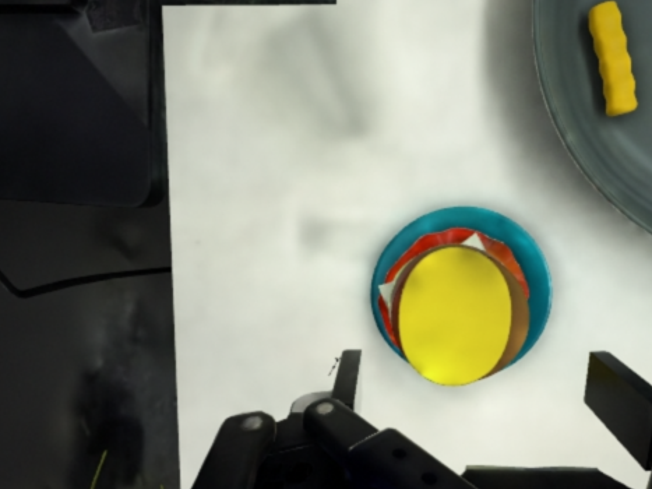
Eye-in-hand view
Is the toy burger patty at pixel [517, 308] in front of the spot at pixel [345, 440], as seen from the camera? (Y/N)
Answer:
N
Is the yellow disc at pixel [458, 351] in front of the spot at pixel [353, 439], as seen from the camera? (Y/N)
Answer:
N
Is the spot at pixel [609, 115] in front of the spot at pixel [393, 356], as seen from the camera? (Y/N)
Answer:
Y
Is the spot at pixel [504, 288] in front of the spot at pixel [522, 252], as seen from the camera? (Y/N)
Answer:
Y
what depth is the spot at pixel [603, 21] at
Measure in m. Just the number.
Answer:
0.178
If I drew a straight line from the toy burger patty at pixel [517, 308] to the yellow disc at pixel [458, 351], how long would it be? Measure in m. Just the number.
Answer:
0.035
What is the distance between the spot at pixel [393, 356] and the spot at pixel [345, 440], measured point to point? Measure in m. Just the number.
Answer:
0.154
